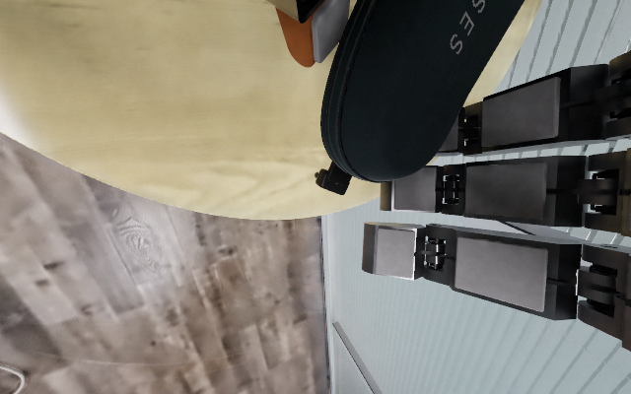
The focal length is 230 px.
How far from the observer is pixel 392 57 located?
0.088m

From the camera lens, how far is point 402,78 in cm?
9.1

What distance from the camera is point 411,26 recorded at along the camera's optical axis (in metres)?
0.085

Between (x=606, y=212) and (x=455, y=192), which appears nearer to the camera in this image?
(x=606, y=212)

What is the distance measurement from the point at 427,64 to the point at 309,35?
49 mm

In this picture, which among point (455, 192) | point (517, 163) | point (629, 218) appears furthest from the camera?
point (455, 192)

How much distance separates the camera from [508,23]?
0.106 m

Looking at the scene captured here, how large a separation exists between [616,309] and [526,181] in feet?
0.178

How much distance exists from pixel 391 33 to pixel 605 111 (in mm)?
94

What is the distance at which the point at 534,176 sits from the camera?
105mm

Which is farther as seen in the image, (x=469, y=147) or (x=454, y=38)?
(x=469, y=147)

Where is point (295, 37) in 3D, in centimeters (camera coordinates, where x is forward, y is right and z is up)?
(10.3, -0.9, 7.0)

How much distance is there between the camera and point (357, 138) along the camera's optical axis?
0.337 feet

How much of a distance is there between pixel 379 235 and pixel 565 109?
0.099 m

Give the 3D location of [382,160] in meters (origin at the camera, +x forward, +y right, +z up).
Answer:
(0.105, 0.030, 0.017)

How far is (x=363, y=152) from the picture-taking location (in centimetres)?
10.5

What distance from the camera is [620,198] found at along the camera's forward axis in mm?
88
